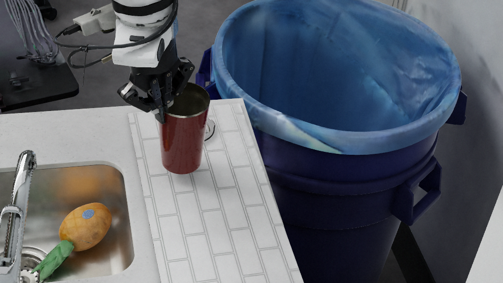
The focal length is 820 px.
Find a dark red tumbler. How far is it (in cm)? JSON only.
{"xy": [181, 159], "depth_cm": 138.0}
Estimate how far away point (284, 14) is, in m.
2.012
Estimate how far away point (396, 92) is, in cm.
206.6
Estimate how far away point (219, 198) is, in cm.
141.1
